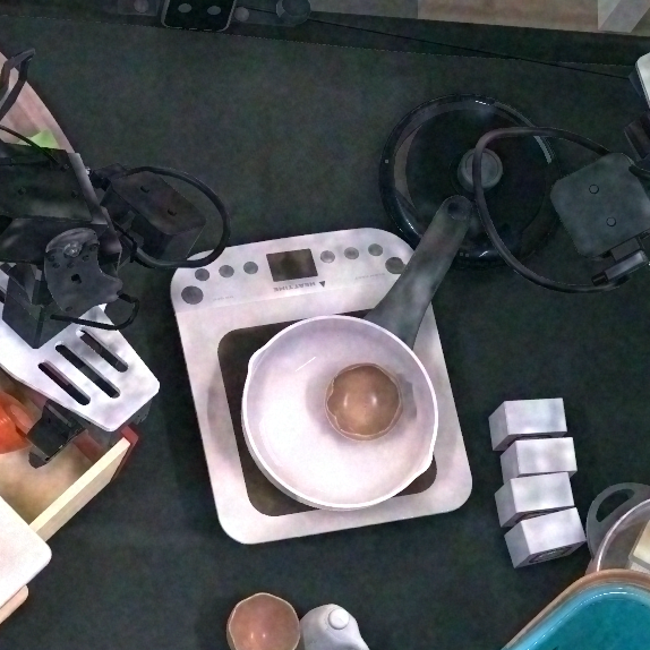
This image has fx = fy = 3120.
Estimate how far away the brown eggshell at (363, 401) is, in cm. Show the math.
Physical span ≈ 4.6 cm
Edges: (363, 362), (363, 441)
Span in pixels = 441 − 362 = 79 px
Distance from the camera = focal length × physical span ÷ span in pixels = 3120 × 4.6 ÷ 79 = 181.7 cm
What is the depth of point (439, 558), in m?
1.851
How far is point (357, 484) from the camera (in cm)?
181.6
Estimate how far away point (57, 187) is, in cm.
153.3
